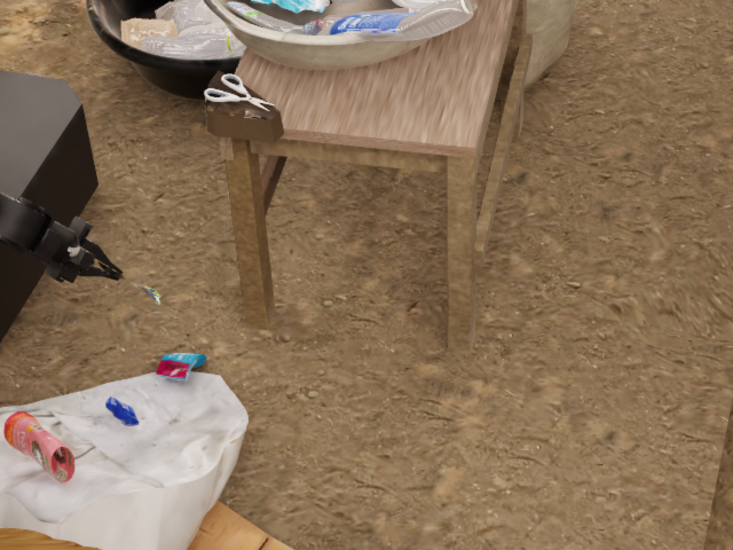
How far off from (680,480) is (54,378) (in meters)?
1.133

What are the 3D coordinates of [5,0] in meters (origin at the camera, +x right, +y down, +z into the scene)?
(-0.848, -0.644, 3.930)

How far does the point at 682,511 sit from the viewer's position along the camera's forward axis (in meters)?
2.788

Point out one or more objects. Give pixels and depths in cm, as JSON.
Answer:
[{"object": "large bottle", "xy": [375, 24], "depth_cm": 272.5}, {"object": "pink printed wrapper", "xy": [63, 469], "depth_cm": 271.1}]

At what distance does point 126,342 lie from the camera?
3.119 m

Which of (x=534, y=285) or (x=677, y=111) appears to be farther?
(x=677, y=111)

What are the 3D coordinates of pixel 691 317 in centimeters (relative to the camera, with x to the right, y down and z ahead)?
(59.9, 7.9, 310.6)

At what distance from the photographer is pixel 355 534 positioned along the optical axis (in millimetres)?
2781

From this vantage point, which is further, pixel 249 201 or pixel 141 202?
pixel 141 202

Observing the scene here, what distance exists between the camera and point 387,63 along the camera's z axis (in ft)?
9.447

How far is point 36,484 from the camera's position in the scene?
2706mm

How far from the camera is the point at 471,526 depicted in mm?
2784

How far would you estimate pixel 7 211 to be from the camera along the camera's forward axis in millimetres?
2556

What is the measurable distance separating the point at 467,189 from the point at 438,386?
16.20 inches

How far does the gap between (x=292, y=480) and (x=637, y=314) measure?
0.731 m

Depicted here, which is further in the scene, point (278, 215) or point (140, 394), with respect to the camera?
point (278, 215)

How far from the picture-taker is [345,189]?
340.3cm

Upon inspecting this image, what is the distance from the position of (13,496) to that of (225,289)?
684 mm
